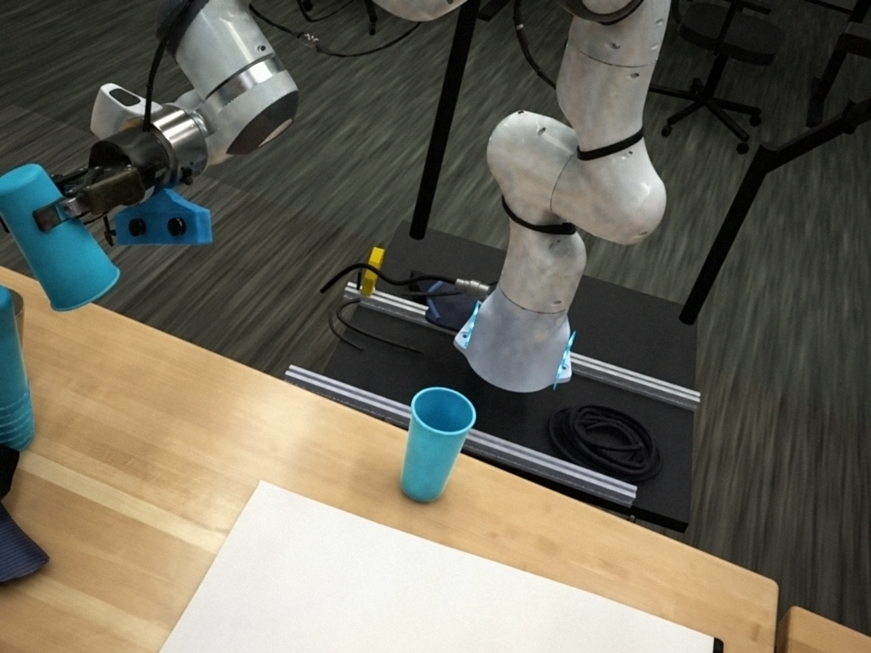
How far does the camera sit from the light blue cup near [429, 474], in millimeters? Number only. -> 1156
Tell me if the light blue cup near [429, 474] is wider than 100mm. True or false? -> False
Longest visible extent of the light blue cup near [429, 474], in millimeters? Number only. -> 142
